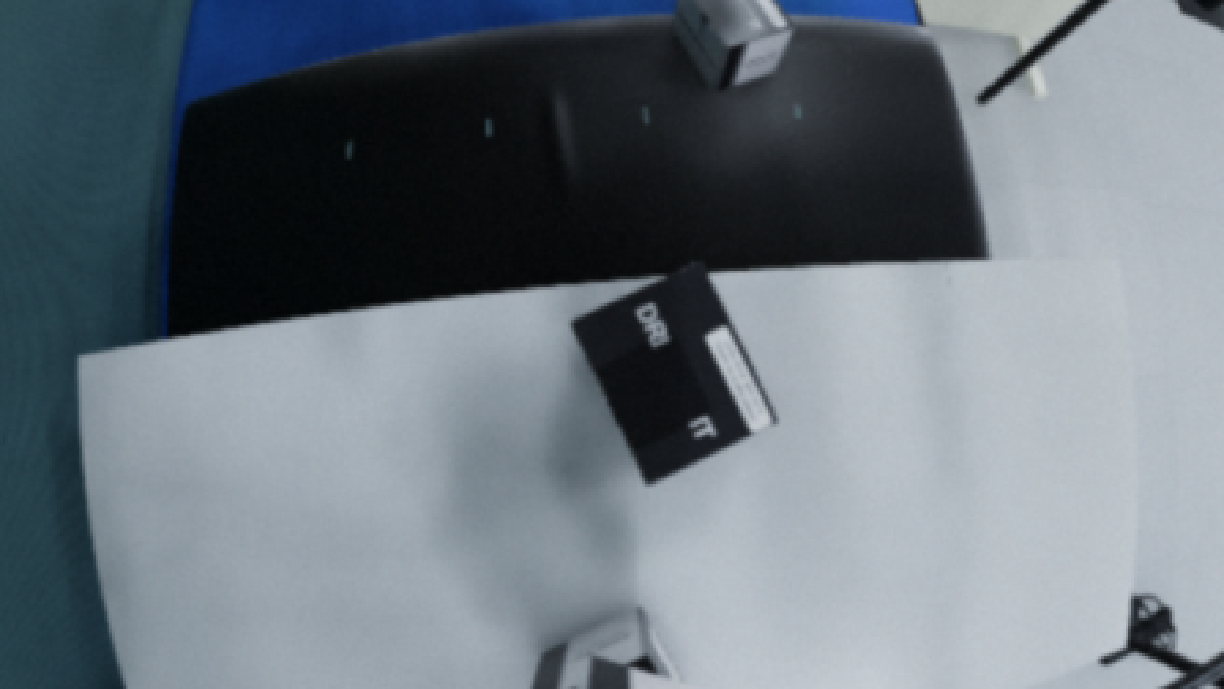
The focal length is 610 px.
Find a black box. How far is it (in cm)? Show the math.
Location: (700, 386)
Edges: (634, 290), (712, 454)
Size in the image = √((712 - 634)² + (454 - 290)²) = 182 px
Real size ≈ 5.7 cm
Distance = focal length · real size / size in the image = 610 · 5.7 / 182 = 19.1 cm
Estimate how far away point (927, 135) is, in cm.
35.7
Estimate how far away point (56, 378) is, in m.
0.32
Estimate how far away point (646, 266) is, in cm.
35.3
